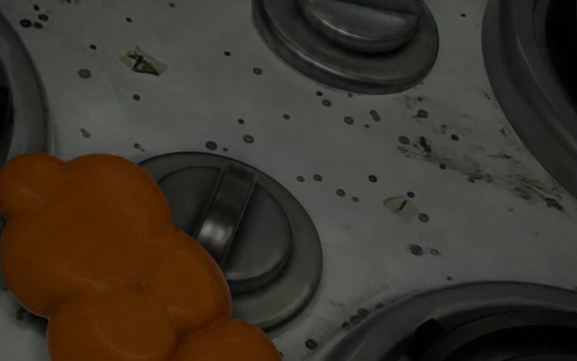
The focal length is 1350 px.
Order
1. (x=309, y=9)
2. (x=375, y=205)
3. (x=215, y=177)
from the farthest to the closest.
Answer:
(x=309, y=9) → (x=375, y=205) → (x=215, y=177)

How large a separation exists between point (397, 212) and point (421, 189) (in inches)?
0.47

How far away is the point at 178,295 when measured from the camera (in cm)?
26.8

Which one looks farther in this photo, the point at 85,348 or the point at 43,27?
the point at 43,27

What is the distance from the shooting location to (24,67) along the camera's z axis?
31.7cm

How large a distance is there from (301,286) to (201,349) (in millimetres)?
48

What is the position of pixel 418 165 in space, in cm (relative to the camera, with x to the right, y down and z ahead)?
(3.4, -0.4, 35.0)

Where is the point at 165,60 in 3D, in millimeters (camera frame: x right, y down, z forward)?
(-32, -31, 348)

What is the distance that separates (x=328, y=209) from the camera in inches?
13.05

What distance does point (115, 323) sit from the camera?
263mm

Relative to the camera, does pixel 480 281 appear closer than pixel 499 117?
Yes

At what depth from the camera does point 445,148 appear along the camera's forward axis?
358 millimetres

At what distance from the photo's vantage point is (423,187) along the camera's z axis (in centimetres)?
34.6

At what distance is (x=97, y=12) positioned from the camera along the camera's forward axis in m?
0.35

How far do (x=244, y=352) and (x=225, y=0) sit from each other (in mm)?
135

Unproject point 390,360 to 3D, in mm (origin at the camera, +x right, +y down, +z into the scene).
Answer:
(23, 40, 297)

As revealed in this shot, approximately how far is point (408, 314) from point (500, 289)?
0.087 feet

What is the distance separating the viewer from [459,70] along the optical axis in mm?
380

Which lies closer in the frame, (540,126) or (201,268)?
(201,268)

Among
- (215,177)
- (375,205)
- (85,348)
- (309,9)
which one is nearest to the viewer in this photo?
(85,348)

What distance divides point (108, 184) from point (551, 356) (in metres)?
0.10

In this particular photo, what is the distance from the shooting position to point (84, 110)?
32.9 centimetres

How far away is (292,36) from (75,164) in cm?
9.7
